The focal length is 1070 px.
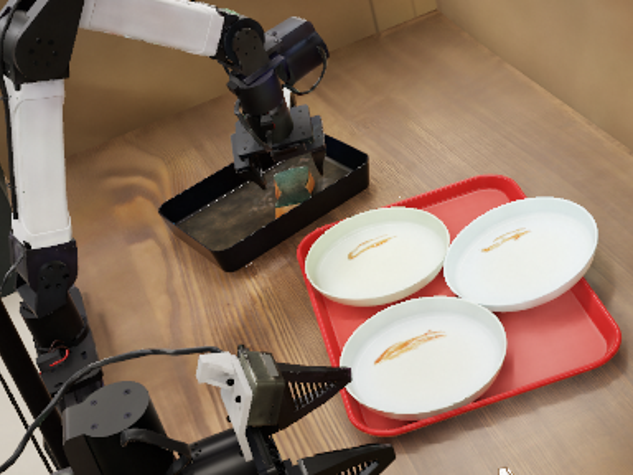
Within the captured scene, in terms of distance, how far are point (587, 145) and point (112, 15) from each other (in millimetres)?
656

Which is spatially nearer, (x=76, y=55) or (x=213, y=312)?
(x=213, y=312)

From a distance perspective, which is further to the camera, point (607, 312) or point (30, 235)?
point (30, 235)

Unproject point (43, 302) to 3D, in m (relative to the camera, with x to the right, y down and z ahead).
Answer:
(-0.319, 0.076, 1.256)

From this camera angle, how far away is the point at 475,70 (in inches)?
66.95

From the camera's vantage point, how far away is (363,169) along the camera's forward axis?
1.472 meters

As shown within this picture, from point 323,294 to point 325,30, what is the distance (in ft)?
2.360

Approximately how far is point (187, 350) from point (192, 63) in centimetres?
103.9

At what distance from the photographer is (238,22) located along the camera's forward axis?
1.273 metres

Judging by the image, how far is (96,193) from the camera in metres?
1.694

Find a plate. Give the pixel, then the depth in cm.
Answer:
(398, 266), 132.7 cm

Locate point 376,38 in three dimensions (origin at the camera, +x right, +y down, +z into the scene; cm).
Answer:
(10.6, -35.1, 188.9)

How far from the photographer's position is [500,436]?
1.068 metres

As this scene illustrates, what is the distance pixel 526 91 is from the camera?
160.4 centimetres

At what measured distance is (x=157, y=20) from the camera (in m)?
1.225

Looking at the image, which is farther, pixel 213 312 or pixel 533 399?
pixel 213 312

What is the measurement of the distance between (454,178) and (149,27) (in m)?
0.477

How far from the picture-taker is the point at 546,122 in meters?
1.519
